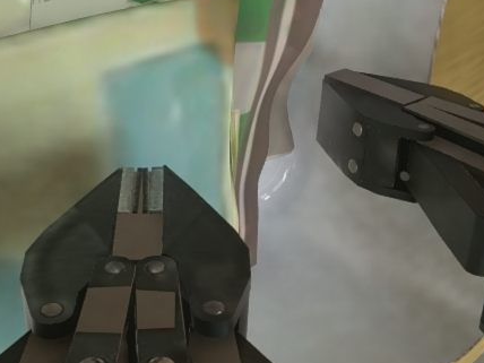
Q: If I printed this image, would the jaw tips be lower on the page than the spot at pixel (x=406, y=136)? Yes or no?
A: Yes.
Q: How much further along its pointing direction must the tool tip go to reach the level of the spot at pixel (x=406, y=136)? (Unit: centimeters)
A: Around 5.7 centimetres.
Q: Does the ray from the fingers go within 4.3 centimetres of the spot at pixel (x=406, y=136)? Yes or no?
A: No.
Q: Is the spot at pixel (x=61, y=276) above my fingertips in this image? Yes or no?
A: No.
